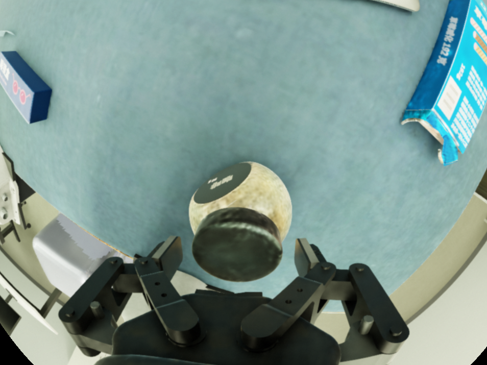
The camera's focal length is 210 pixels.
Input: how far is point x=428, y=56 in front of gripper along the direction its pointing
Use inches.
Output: 1.2 inches
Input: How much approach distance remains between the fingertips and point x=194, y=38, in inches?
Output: 1.4 inches
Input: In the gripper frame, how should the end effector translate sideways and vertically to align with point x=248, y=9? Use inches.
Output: 0.3 inches to the right, 8.0 inches up
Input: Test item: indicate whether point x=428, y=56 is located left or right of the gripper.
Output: Right
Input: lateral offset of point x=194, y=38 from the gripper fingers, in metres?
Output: 0.044 metres to the left
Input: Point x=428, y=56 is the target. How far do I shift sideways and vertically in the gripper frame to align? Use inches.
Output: 8.8 inches to the right, 7.4 inches up
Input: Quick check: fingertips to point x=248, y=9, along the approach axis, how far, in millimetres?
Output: 27 millimetres
